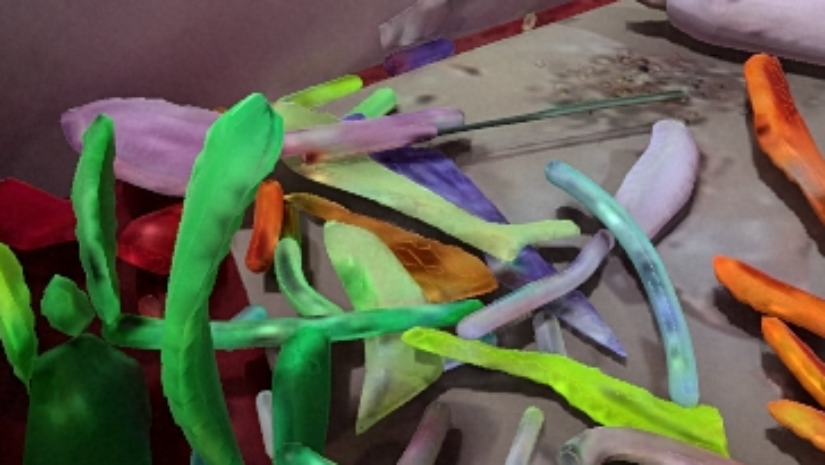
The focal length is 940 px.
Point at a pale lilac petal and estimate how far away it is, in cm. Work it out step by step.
Location: (674, 164)
Opposite edges: (635, 164), (689, 194)
Span in pixels = √((689 - 635)² + (194 - 164)²) = 62 px
Physical span ≈ 1.7 cm
Distance from the camera = focal length × physical span / span in pixels = 940 × 1.7 / 62 = 25.8 cm
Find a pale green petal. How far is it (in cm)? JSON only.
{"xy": [420, 205], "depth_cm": 25.4}
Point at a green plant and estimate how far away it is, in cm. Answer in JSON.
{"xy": [89, 420], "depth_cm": 19.1}
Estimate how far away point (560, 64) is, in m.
0.313
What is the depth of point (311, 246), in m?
0.263
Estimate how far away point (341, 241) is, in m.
0.237
